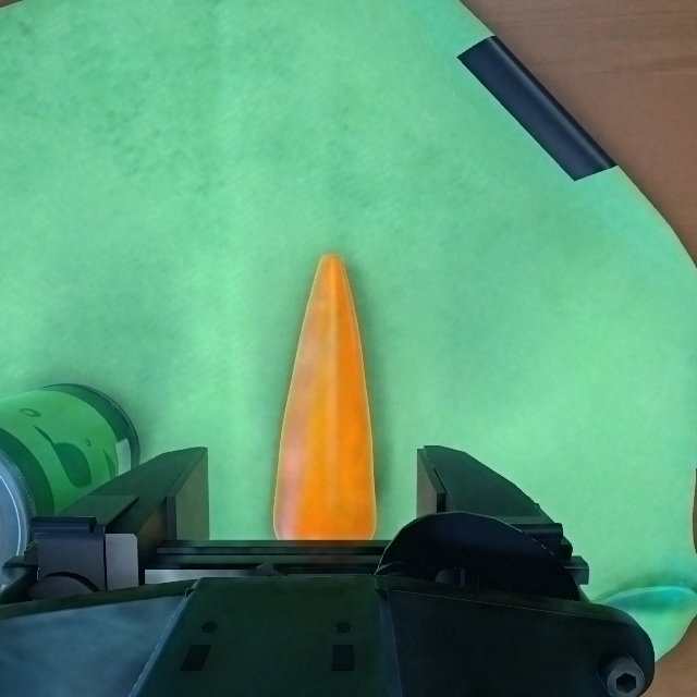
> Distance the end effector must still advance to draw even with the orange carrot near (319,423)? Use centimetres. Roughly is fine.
1cm ahead.
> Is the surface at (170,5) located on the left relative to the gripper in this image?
yes
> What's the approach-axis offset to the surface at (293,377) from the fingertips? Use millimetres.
About 21mm, forward only.
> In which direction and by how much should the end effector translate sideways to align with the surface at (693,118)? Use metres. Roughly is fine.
My estimate is 0.12m to the right.
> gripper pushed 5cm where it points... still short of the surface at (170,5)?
no
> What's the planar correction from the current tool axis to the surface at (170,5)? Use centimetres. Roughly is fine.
You'd move 4cm to the left and 14cm up.
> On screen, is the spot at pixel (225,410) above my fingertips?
Yes.
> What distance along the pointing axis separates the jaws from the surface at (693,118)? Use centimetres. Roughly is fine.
4cm in the pointing direction.
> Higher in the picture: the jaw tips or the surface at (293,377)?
In the picture, the surface at (293,377) appears higher than the jaw tips.
